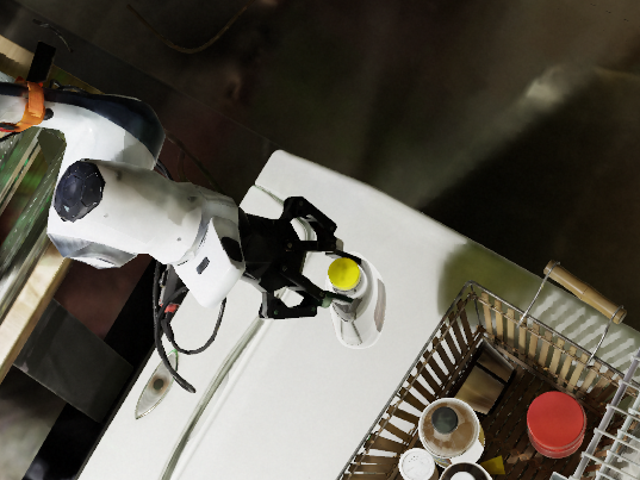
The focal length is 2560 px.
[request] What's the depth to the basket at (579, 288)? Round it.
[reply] I'd estimate 2.9 m.
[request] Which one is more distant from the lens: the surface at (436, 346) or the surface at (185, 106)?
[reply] I'd go with the surface at (185, 106).
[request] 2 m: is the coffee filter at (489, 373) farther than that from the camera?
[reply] Yes
